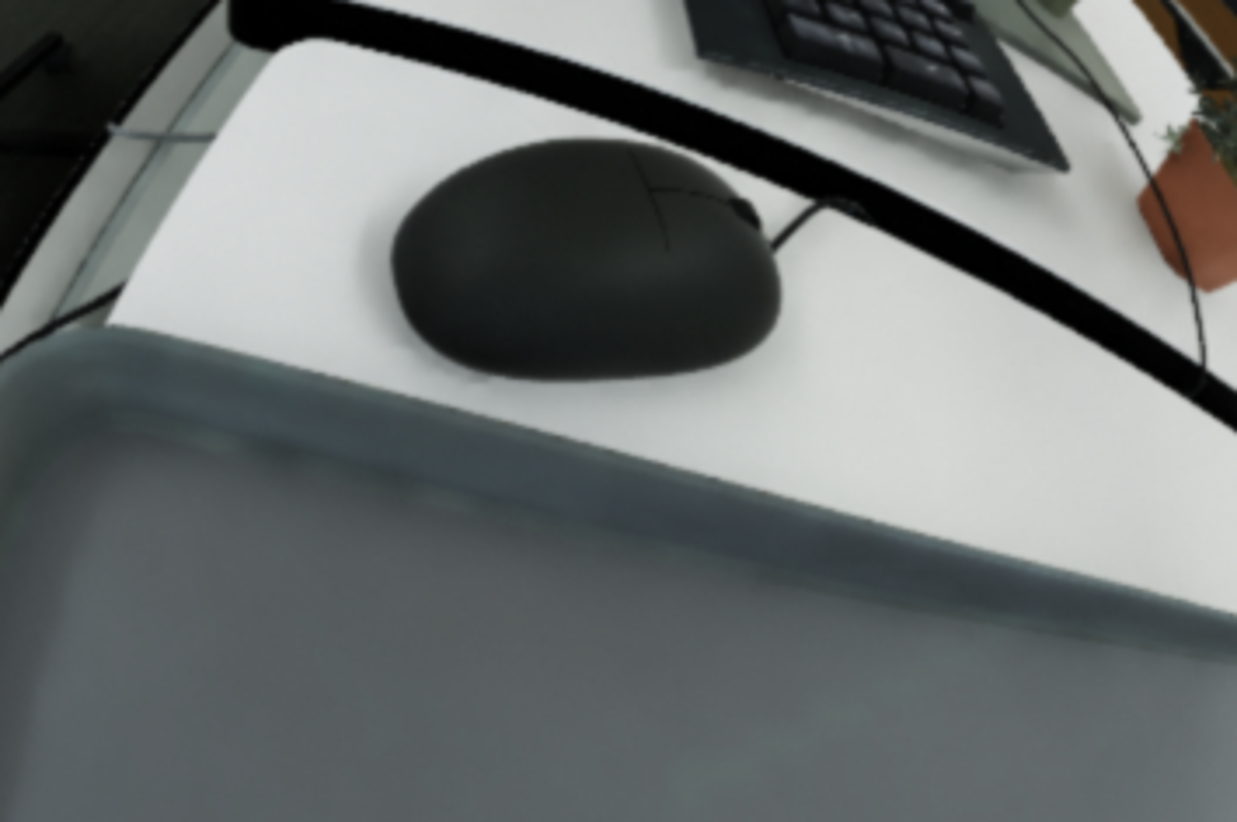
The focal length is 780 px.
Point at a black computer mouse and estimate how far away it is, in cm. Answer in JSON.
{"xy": [587, 217], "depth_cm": 15.9}
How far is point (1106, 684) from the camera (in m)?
0.191
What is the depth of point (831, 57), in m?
0.231
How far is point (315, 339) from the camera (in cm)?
16.9
